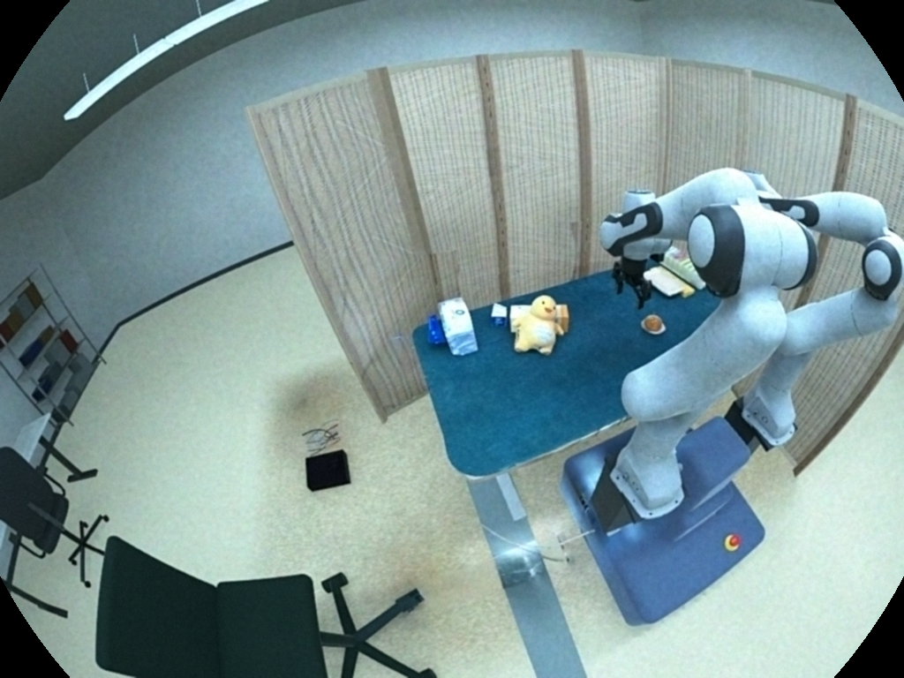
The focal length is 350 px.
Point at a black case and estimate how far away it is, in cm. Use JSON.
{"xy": [326, 470], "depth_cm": 172.1}
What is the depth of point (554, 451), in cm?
91.0
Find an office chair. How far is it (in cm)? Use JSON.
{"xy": [263, 634], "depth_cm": 74.4}
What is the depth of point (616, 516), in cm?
84.4
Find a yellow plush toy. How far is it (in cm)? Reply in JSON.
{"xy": [528, 335], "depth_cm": 115.9}
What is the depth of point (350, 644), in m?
0.941
